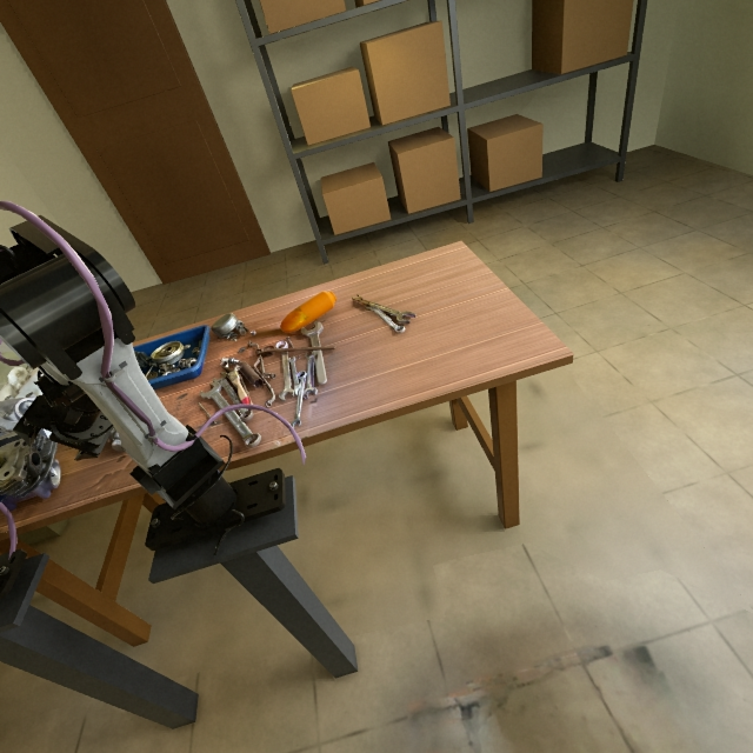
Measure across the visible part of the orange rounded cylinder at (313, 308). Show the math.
Actual span ≈ 15.0 cm
Edges: (281, 330), (333, 295)
Span in pixels = √((333 − 281)² + (330 − 295)²) = 63 px
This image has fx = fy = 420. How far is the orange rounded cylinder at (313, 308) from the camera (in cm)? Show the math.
Distance from the camera = focal length × actual span ÷ span in pixels = 420 × 15.0 ÷ 63 = 100.0 cm
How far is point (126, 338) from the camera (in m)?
0.376
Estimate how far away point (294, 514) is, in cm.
60.4
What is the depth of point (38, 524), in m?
0.728
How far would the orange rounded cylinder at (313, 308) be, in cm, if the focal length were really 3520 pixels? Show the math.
Distance from the camera = focal length × actual span ÷ span in pixels = 3520 × 15.0 ÷ 63 = 838.1 cm
